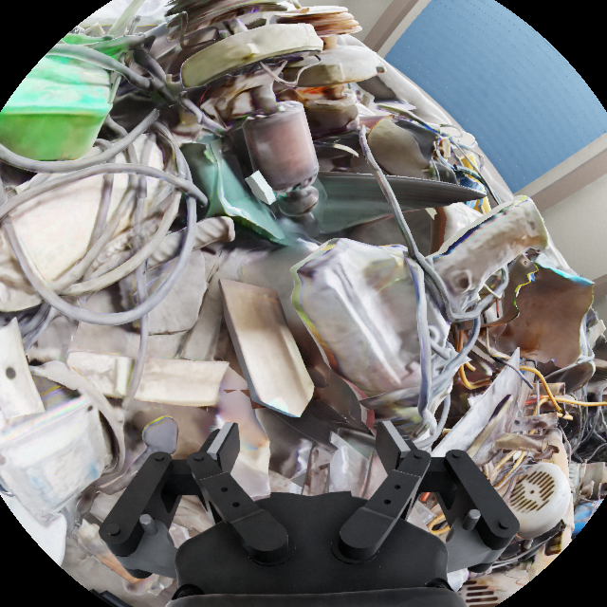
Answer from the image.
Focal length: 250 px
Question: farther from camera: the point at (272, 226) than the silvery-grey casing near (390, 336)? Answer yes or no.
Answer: Yes

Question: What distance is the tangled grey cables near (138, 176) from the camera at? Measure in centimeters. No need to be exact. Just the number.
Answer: 17

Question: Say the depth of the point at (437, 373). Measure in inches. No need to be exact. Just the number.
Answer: 9

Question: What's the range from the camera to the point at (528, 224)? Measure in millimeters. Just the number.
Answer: 133

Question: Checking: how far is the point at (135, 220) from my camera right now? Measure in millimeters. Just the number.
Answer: 191

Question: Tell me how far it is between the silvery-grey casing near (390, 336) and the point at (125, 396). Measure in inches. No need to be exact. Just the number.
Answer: 10

